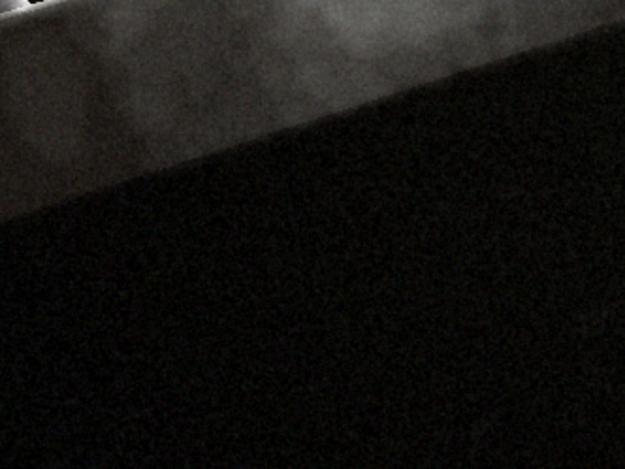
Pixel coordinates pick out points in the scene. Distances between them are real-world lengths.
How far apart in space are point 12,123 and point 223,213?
3.4 cm

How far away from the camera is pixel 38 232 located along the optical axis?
344 millimetres

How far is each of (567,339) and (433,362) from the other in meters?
0.026

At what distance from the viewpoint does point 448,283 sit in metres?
0.388

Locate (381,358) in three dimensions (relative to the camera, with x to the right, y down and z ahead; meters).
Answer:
(0.011, 0.019, 0.388)

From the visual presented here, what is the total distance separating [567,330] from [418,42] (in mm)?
57

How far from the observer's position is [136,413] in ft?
1.206

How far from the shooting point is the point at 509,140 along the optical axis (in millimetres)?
380

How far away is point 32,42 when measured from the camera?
0.385 meters

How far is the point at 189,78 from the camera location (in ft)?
1.226

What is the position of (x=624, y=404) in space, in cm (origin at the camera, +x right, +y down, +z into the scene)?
(5.2, 2.8, 42.1)

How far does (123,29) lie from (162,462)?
0.067m

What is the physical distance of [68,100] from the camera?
369 mm

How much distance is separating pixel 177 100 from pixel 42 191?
1.18 inches

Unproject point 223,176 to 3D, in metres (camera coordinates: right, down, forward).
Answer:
(-0.013, -0.008, 0.356)

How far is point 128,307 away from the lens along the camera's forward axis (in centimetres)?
35.8

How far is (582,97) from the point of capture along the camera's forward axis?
1.260ft
